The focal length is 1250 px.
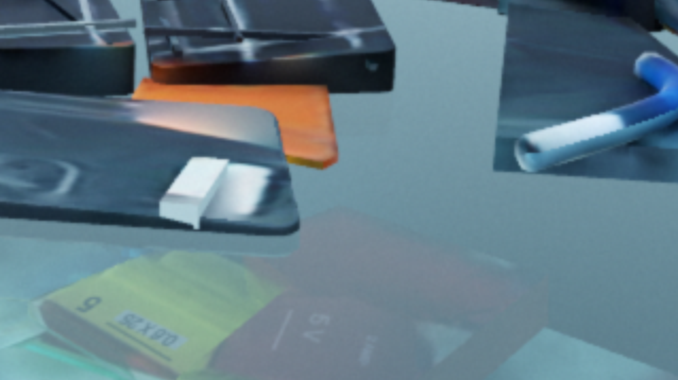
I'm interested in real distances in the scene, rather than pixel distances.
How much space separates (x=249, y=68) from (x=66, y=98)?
0.190ft

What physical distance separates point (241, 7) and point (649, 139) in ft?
0.529

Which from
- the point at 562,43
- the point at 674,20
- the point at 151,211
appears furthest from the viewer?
the point at 674,20

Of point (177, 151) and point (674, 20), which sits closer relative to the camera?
point (177, 151)

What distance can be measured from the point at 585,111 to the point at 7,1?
7.96 inches

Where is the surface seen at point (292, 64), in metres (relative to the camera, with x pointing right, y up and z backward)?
(-0.015, 0.040, -0.395)

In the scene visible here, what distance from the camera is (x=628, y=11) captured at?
0.462m

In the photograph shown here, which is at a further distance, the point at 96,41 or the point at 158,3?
the point at 158,3

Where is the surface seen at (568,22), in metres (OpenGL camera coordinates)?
(0.084, 0.061, -0.451)

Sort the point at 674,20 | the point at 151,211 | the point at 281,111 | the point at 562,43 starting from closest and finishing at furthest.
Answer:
the point at 151,211
the point at 281,111
the point at 562,43
the point at 674,20

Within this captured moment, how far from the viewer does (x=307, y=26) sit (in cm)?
42.0

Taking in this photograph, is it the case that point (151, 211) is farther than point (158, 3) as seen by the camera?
No

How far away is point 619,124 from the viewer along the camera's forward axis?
13.04 inches

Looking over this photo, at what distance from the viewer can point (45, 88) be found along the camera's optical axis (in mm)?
389

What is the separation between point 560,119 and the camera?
13.97 inches

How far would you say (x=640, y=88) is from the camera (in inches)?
15.11

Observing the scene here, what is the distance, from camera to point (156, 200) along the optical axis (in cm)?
31.3

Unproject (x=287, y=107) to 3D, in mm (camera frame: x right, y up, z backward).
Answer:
(-15, 25, -380)

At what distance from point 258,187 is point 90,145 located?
51mm

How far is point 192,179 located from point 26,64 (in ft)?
0.313

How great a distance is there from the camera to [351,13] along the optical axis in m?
0.430

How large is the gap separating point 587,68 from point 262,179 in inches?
5.08

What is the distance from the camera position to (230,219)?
1.003 ft
